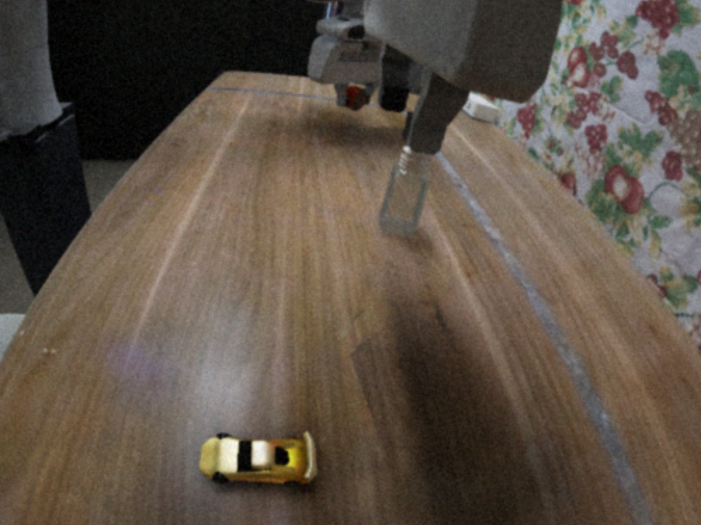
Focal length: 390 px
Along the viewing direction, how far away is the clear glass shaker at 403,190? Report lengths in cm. About 38.0 centimetres.
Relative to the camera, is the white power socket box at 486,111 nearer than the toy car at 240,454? No.
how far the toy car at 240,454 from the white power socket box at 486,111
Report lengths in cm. About 97.9 centimetres.
